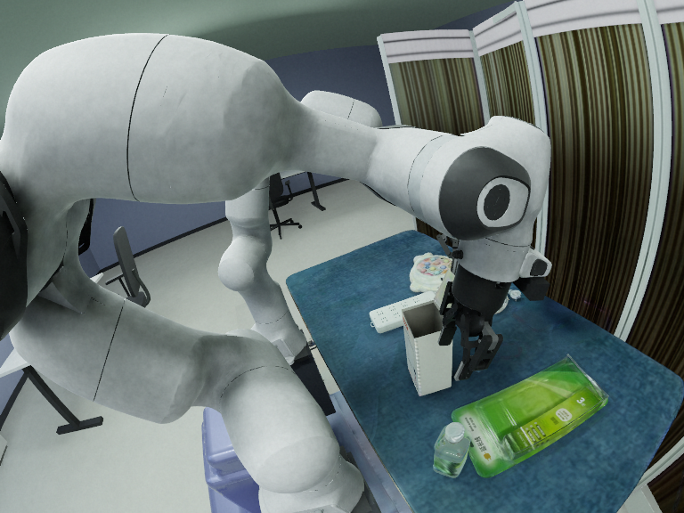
* **the clear water bottle at column 450, row 456 camera distance:** 39.2 cm
* **depth of the green plastic blister package at column 551, row 397:** 47.7 cm
* **distance from camera to pixel column 532, row 505:** 32.3 cm
